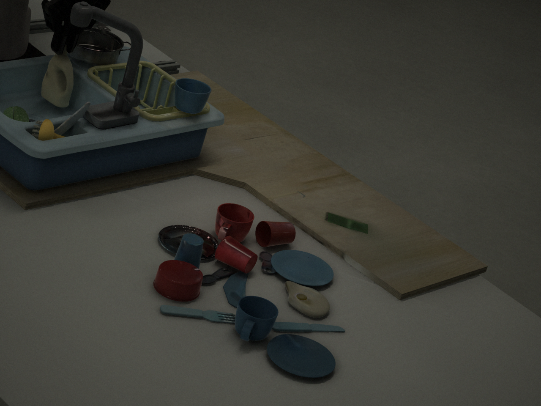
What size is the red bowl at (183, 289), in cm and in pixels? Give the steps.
Actual span ≈ 6.7 cm
Endpoints: (155, 275), (201, 286)
Span in the image = sqrt((201 - 155)^2 + (286 - 275)^2) = 47 px
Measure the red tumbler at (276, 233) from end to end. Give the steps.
Actual span ≈ 6.4 cm
Endpoints: (255, 233), (295, 233)
Span in the image = 295 - 255 = 40 px
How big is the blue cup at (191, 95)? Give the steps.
Actual span ≈ 5.5 cm
Endpoints: (175, 90), (207, 101)
Span in the image = sqrt((207 - 175)^2 + (101 - 90)^2) = 34 px
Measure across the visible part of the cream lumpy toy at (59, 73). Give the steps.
Actual span ≈ 9.2 cm
Endpoints: (52, 104), (66, 50)
Span in the image = sqrt((66 - 52)^2 + (104 - 50)^2) = 56 px
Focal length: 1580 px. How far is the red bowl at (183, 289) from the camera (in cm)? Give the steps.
Distance from the camera = focal length * actual span / span in the image = 1580 * 6.7 / 47 = 225.2 cm
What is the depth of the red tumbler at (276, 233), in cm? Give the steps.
Distance from the camera = focal length * actual span / span in the image = 1580 * 6.4 / 40 = 252.8 cm
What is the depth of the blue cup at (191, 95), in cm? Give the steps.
Distance from the camera = focal length * actual span / span in the image = 1580 * 5.5 / 34 = 255.6 cm
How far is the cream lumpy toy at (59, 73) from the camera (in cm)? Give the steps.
Distance from the camera = focal length * actual span / span in the image = 1580 * 9.2 / 56 = 259.6 cm
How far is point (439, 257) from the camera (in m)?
2.561
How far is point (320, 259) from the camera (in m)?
2.463
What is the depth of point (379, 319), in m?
2.369
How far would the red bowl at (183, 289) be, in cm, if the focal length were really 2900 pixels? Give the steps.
Distance from the camera = focal length * actual span / span in the image = 2900 * 6.7 / 47 = 413.4 cm
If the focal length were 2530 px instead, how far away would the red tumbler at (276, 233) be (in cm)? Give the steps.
Distance from the camera = focal length * actual span / span in the image = 2530 * 6.4 / 40 = 404.8 cm
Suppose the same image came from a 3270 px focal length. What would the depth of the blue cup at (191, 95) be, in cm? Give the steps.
Distance from the camera = focal length * actual span / span in the image = 3270 * 5.5 / 34 = 529.0 cm
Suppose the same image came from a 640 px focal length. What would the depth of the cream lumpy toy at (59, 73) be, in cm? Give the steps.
Distance from the camera = focal length * actual span / span in the image = 640 * 9.2 / 56 = 105.1 cm
